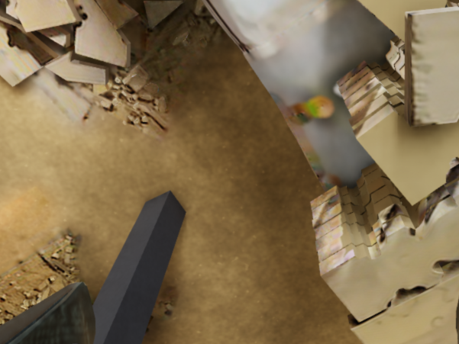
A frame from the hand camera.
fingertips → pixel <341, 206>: 27.3 cm
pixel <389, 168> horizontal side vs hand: Right
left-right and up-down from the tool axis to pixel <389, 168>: Right 7.4 cm, down 5.8 cm
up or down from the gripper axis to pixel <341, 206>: Down
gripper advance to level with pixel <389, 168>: 17.1 cm
